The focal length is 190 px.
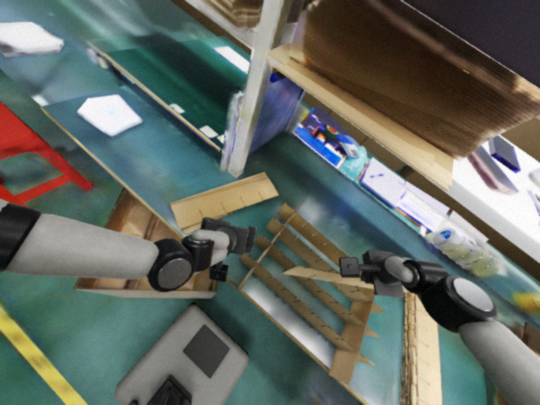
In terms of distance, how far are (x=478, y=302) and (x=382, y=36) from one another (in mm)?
444

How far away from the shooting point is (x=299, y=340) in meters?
0.615

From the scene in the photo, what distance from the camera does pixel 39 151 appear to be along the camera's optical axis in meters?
1.046

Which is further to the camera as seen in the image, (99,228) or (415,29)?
(415,29)

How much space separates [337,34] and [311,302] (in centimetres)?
76.5

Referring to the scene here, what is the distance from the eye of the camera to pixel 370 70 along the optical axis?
14.52 inches

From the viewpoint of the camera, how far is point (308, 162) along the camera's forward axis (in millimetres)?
1054

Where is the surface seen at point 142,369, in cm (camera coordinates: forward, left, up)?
(90.8, 62.3, -81.7)

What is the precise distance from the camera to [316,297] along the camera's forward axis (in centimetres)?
69.8

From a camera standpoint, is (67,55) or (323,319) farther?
(67,55)

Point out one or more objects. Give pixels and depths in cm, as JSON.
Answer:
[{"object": "light tan board", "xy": [443, 184], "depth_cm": 36.8}, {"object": "grid frame long strip", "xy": [333, 305], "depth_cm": 64.8}, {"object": "brown slotted strip", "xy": [191, 213], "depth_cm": 68.2}, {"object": "red plastic stool", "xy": [19, 139], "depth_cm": 95.8}]

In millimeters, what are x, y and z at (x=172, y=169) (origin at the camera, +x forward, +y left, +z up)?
(773, 404, 138)

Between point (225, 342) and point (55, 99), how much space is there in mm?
1397

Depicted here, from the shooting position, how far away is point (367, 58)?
360 mm

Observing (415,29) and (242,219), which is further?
(242,219)

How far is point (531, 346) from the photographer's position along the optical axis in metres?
0.713

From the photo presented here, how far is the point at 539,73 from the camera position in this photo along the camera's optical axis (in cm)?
29.0

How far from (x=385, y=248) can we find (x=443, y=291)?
2.410ft
